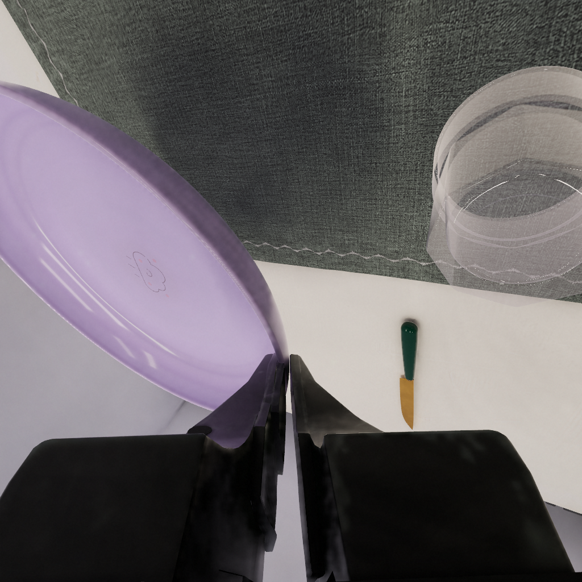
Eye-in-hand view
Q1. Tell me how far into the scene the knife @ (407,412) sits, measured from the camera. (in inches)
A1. 15.6in

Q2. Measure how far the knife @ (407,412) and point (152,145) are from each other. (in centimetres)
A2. 40.2cm

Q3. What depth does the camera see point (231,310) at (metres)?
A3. 0.167m

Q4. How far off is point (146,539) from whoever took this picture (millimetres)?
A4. 29mm

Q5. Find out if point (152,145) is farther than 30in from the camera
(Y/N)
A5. N

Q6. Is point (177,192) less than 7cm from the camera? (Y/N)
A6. N

